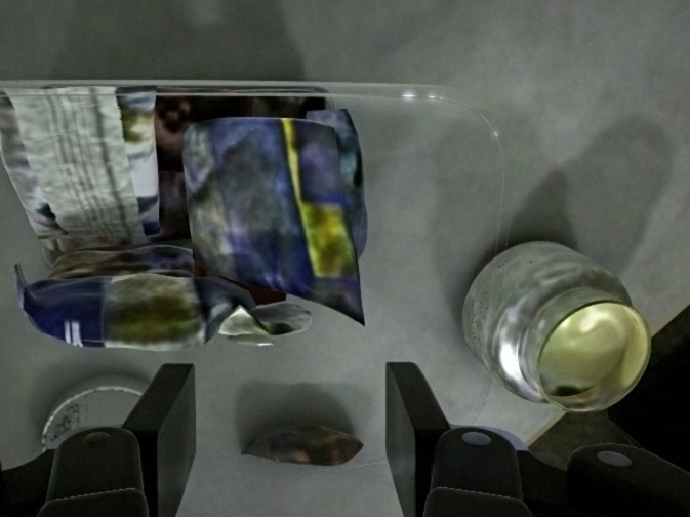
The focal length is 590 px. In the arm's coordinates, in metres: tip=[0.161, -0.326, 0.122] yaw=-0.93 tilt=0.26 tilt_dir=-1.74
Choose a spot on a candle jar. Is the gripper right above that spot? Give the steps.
Candle jar: pixel (577, 314)
Going straight down, the gripper lands at: (251, 276)
Offset right in the image ≈ 0.162 m
Offset up in the image ≈ -0.042 m
Image right, in the arm's axes = (cos(yaw), sin(yaw)) = (cos(-0.93), sin(-0.93)) = (0.598, -0.802)
Image up, in the arm's axes = (-sin(yaw), cos(yaw)) = (0.802, 0.598)
Move = offset right * image right + offset up * image up = 0.162 * (0.598, -0.802) + (-0.042) * (0.802, 0.598) = (0.063, -0.155) m
New position = tip + move = (0.161, -0.326) + (0.063, -0.155) = (0.224, -0.481) m
Distance to move = sqrt(0.063^2 + (-0.155)^2) = 0.167 m
Lined up (within 0.02 m)? 0.167 >= 0.02, so no
